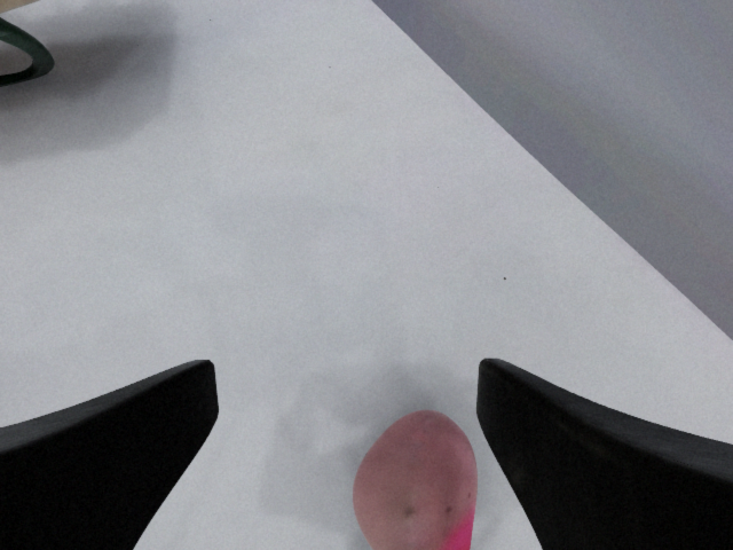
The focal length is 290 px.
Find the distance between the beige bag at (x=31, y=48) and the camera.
Depth: 24.4 cm.
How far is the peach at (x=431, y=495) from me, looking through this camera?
About 12.0 cm.
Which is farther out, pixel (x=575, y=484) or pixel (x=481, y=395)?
Pixel (x=481, y=395) lies farther out.
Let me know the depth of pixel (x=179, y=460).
The camera is 7.9 cm from pixel (x=179, y=460).
